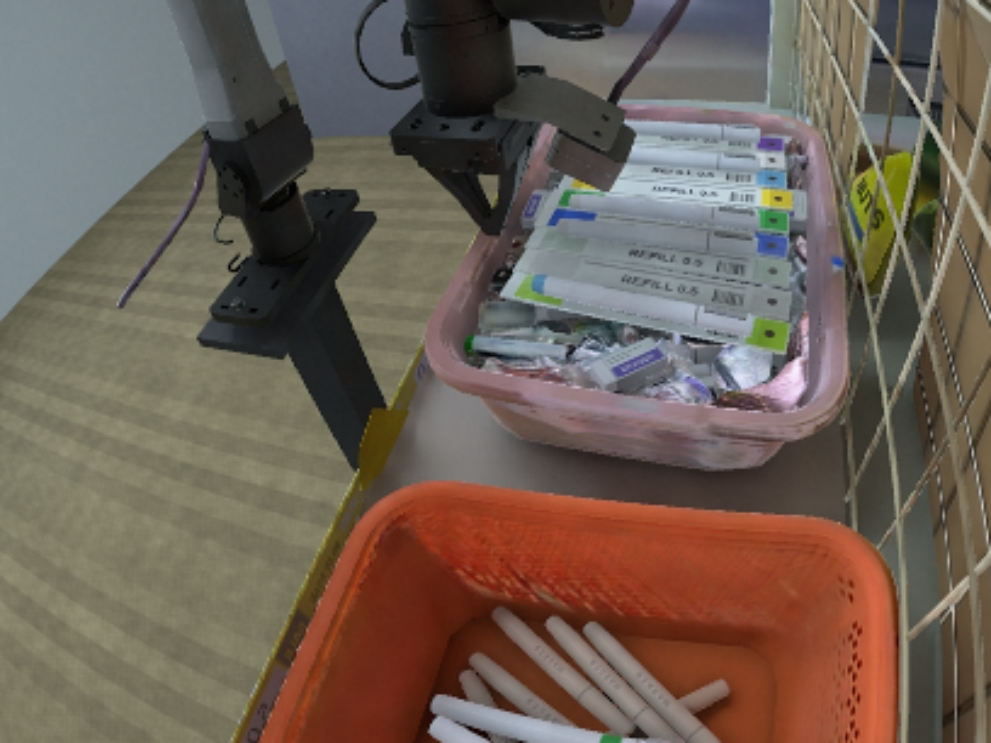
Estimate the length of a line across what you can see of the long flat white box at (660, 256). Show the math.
Real span ≈ 18.3 cm
Edges: (529, 238), (788, 275)
Apparent span = sqrt((788 - 529)^2 + (275 - 238)^2) = 262 px
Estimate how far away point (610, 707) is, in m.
0.271
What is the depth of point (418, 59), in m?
0.345
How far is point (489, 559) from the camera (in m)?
0.314
